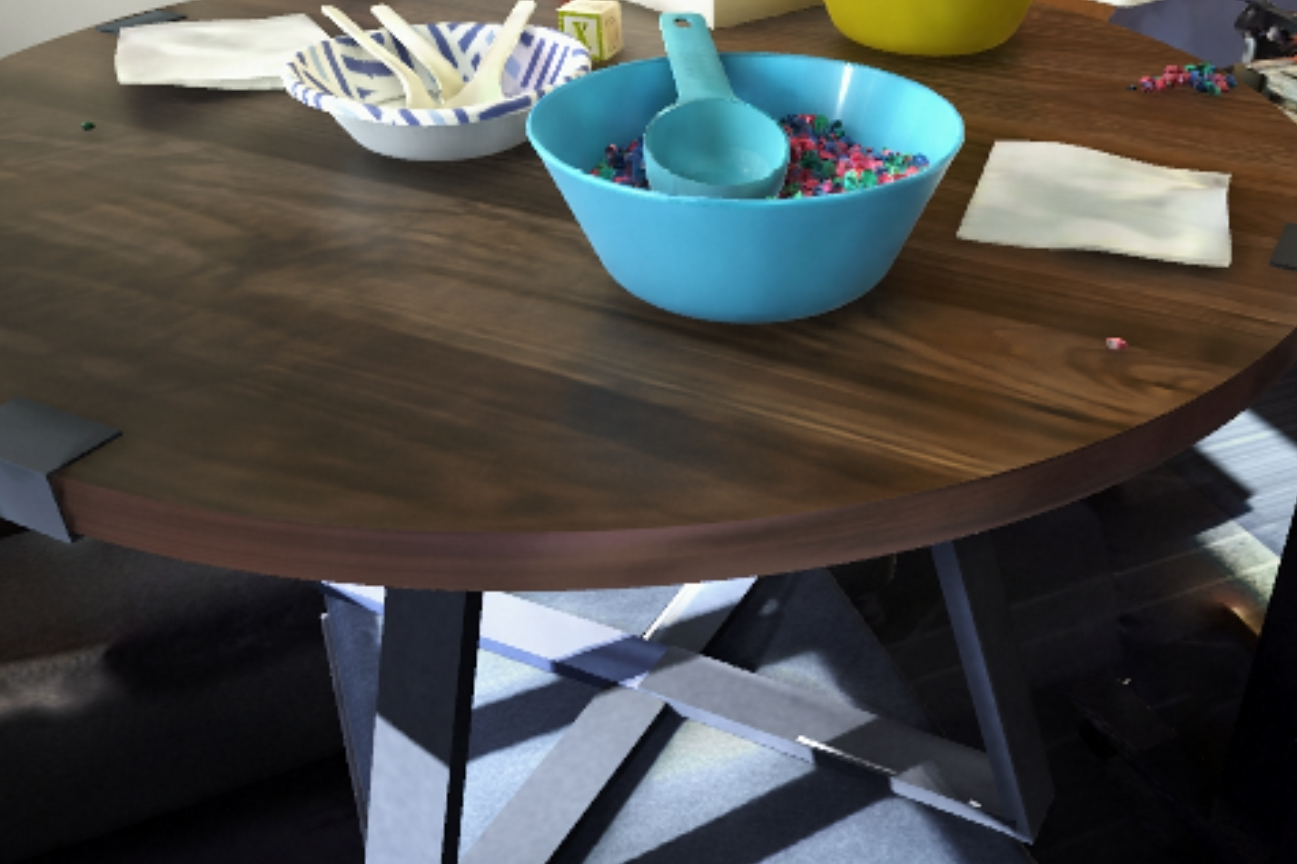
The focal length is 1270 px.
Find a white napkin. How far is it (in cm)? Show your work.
Position in the image: (1023, 181)
Endpoints: (975, 188), (1228, 213)
Size in the image = √((1228 − 975)² + (213 − 188)²) = 254 px
Physical size ≈ 12.1 cm
Depth = focal length × physical size ÷ size in the image = 1270 × 12.1 ÷ 254 = 60.5 cm
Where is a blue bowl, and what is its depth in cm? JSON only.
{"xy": [747, 241], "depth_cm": 45.7}
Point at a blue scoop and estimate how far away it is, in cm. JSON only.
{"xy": [731, 159], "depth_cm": 55.3}
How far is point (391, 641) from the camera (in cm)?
65.9
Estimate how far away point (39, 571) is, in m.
1.402
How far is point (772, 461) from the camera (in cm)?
42.8
